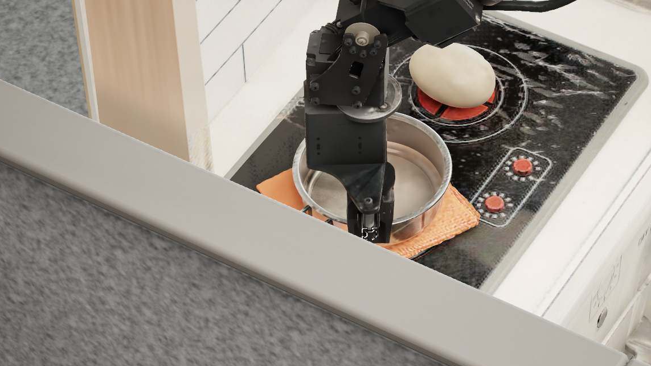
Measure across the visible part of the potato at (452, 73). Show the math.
Real size: about 5.8 cm
Opposite edges: (413, 54), (492, 93)
Apparent size = sqrt((492 - 413)^2 + (93 - 54)^2) = 88 px
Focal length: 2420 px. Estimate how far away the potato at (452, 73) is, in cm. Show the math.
Distance = focal length * real size / apparent size = 2420 * 5.8 / 88 = 159.5 cm
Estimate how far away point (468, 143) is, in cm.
156.6
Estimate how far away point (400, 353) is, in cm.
116.1
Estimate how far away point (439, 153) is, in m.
1.52
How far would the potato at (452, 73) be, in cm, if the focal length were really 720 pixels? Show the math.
Distance = focal length * real size / apparent size = 720 * 5.8 / 88 = 47.5 cm
